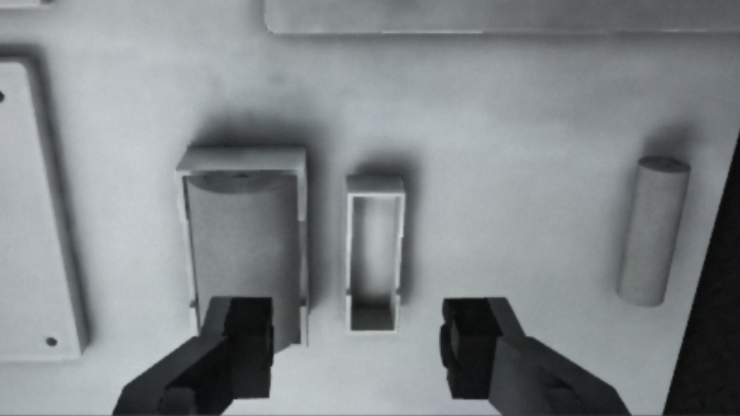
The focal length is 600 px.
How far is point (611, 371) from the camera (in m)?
0.23
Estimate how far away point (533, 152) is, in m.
0.20
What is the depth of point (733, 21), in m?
0.17
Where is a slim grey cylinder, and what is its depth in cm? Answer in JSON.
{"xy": [655, 241], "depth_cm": 19.4}
